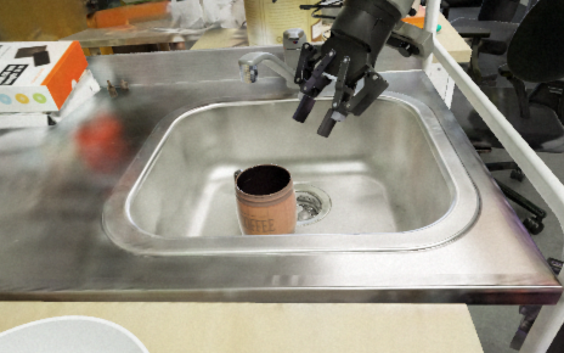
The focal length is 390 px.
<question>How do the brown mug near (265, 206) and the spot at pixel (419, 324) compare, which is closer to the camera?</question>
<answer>The spot at pixel (419, 324)</answer>
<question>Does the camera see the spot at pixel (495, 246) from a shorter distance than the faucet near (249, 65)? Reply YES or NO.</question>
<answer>YES</answer>
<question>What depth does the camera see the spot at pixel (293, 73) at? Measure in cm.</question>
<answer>66.0 cm</answer>
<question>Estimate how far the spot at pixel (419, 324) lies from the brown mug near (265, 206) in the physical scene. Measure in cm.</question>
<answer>28.2 cm</answer>
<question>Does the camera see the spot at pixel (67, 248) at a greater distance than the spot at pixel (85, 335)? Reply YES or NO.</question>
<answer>YES</answer>
